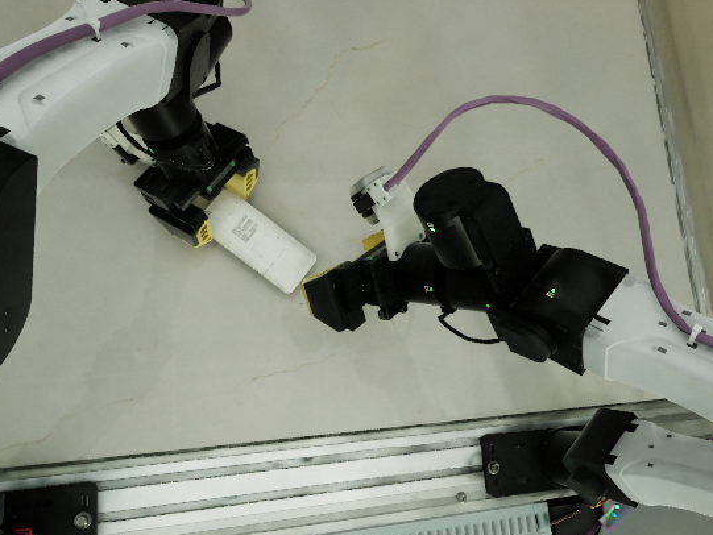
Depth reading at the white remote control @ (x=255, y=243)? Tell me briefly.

About 634 mm.

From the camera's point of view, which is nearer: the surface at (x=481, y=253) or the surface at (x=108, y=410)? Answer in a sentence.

The surface at (x=481, y=253) is closest.

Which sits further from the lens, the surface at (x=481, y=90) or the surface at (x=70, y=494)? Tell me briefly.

the surface at (x=481, y=90)

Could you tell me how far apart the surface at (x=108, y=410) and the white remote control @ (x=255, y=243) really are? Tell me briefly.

About 227 mm.

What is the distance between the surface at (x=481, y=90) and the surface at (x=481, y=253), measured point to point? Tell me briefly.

Around 420 mm, point to point.

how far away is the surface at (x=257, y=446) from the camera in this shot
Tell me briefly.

Roughly 610 mm.

